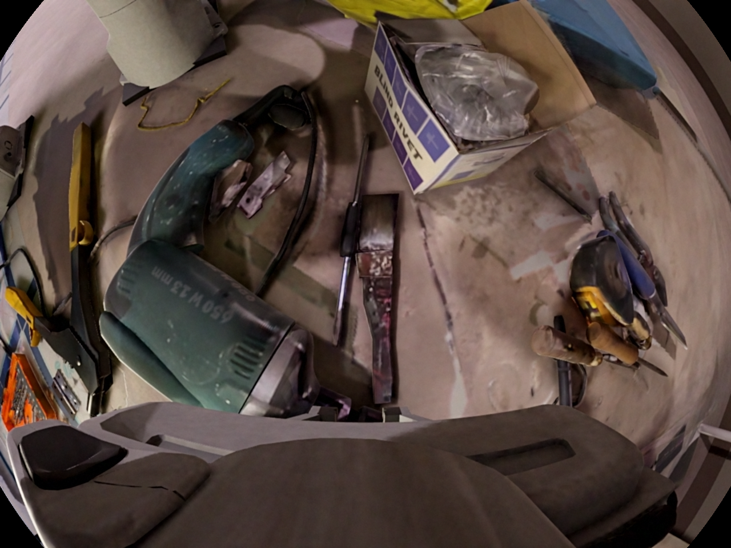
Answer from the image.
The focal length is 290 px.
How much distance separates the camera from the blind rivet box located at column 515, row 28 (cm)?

20.5 cm

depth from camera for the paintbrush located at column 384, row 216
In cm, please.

28.4 cm

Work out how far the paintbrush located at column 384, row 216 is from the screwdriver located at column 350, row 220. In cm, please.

3.4 cm

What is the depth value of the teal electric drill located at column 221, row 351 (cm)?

18.1 cm

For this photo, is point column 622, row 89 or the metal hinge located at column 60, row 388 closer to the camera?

the metal hinge located at column 60, row 388

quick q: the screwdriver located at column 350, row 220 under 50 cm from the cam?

yes

